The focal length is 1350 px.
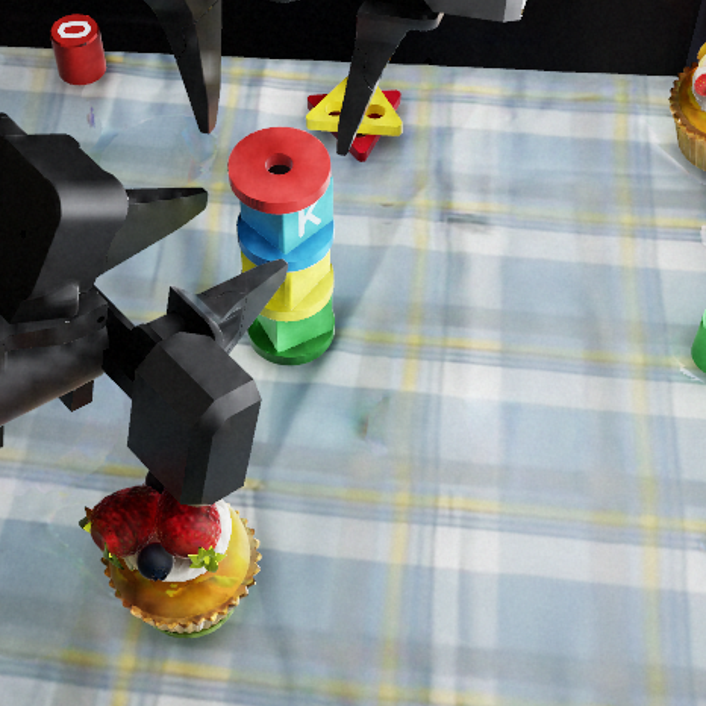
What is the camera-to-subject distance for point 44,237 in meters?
0.46

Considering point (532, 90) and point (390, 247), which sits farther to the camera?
point (532, 90)

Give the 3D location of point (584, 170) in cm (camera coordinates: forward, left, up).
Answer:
(73.7, -12.7, 10.0)

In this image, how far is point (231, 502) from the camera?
0.62 meters

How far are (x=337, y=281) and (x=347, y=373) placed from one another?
0.188 ft

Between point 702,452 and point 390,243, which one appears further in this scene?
point 390,243

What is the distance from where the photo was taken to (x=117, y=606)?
59.0 cm

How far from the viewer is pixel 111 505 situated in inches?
21.00

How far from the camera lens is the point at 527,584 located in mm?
598

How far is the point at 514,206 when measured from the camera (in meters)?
0.72

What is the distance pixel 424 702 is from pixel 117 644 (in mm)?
132

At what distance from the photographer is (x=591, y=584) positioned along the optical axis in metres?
0.60

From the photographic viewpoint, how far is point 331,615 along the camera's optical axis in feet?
1.93

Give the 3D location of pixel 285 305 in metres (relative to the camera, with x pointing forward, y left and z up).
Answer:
(0.623, 0.031, 0.022)

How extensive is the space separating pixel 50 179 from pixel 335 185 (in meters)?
0.29

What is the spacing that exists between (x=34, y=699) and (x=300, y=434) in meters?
0.17

